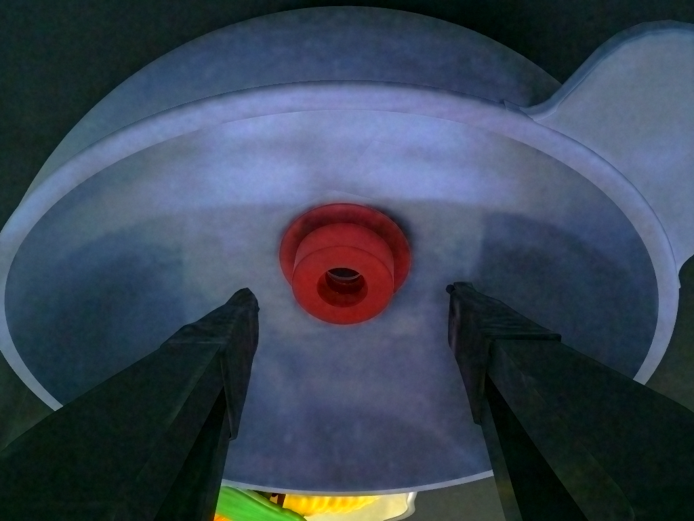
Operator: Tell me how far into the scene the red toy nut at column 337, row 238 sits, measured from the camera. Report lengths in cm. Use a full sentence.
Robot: Relative to the camera, the red toy nut at column 337, row 238 sits at a depth of 15.0 centimetres.
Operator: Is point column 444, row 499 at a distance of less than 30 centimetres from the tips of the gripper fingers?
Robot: yes
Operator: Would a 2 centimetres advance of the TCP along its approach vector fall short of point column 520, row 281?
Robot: no
